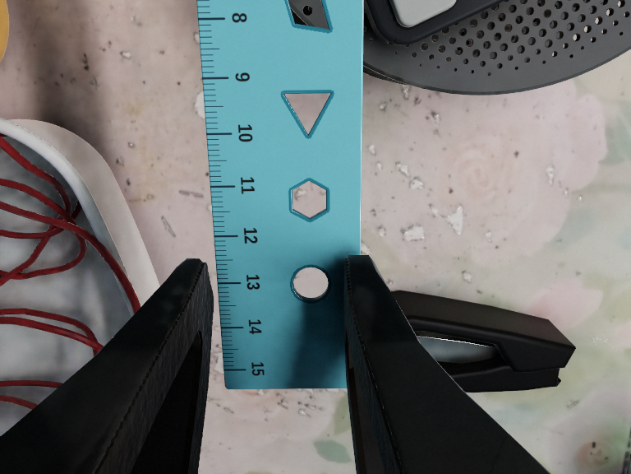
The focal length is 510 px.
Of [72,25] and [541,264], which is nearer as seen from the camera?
[72,25]

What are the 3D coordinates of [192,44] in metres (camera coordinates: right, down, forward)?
(-0.059, -0.092, 0.243)

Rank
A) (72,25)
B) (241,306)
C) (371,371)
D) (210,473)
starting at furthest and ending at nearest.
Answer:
(210,473) > (72,25) > (241,306) > (371,371)

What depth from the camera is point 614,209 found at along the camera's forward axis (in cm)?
28.0

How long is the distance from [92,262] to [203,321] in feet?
0.675

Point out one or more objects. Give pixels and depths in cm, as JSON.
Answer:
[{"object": "red cable", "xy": [57, 228], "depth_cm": 25.4}, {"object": "light blue ruler", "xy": [252, 116], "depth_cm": 9.4}]

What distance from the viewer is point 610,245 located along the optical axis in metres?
0.287

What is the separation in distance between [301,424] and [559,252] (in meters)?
0.185

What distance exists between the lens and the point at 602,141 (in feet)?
0.877

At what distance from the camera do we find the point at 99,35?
24.0 cm

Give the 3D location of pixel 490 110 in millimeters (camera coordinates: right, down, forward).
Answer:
(90, -65, 259)

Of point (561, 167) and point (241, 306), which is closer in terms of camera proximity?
point (241, 306)

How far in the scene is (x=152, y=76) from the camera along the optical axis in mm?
247

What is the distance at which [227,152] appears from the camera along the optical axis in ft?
0.316

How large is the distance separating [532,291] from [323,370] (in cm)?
22.3

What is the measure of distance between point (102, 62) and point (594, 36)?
213 millimetres

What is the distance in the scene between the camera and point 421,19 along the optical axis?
6.54 inches

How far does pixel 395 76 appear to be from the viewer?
187 mm
